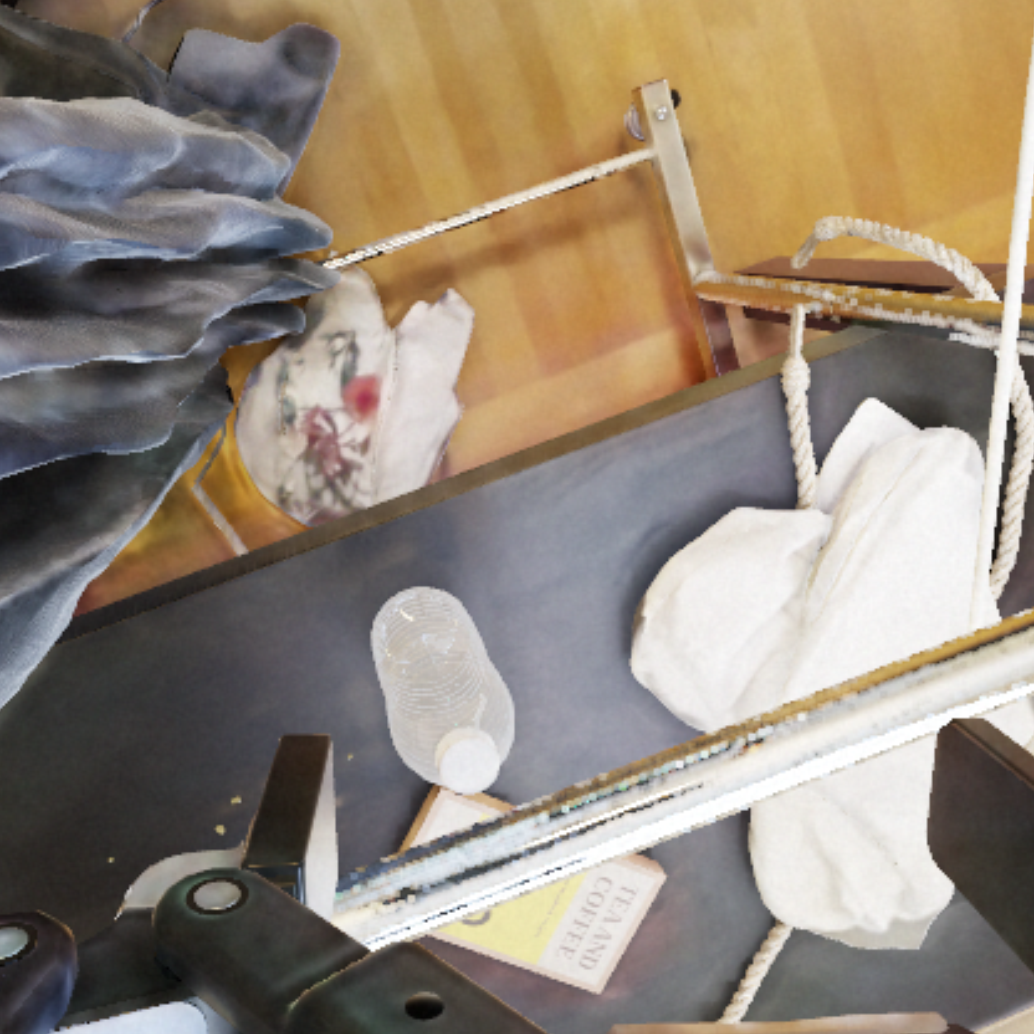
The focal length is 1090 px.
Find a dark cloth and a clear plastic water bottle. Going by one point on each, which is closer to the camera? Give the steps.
Dark cloth: pixel (38, 418), depth ≈ 41.4 cm
Clear plastic water bottle: pixel (416, 649), depth ≈ 58.2 cm
Compare the depths: 41.4 < 58.2
Answer: dark cloth
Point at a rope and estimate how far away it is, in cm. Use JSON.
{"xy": [856, 227], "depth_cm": 77.5}
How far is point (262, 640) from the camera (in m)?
0.678
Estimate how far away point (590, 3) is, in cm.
105.1
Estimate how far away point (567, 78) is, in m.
1.064
